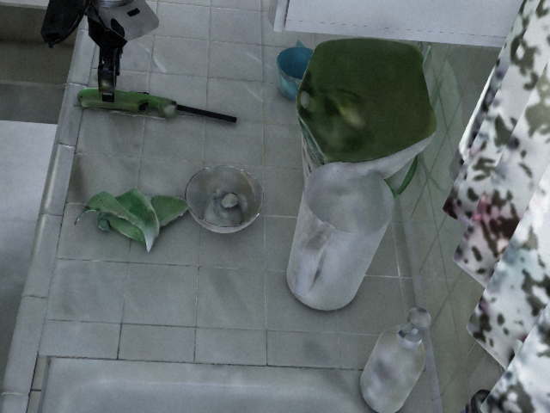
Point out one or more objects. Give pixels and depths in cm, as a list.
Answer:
- bowl (229, 197): 133.8 cm
- green cloth (130, 218): 124.1 cm
- green lighter (165, 103): 146.6 cm

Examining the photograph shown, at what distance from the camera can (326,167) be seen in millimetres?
1173

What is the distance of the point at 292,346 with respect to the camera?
3.947 feet

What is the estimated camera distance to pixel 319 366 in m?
1.188

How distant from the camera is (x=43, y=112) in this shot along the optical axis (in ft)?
5.432

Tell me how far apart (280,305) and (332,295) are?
0.285 ft

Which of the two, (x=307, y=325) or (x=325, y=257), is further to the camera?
(x=307, y=325)

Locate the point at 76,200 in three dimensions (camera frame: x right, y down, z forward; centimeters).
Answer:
(-33.0, -1.1, 132.4)

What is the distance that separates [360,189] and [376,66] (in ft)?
0.707

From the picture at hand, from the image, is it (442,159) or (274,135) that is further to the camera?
(274,135)

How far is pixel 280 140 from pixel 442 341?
496mm

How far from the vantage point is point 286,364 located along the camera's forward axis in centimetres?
118.2

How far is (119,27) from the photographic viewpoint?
125.4 centimetres

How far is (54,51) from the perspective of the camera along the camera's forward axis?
5.957 ft

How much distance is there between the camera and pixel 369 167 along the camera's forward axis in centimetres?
117.3

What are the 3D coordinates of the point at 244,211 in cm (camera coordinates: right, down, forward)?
(-5.1, 0.8, 133.9)

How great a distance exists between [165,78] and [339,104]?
1.447ft

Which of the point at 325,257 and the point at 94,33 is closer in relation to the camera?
the point at 325,257
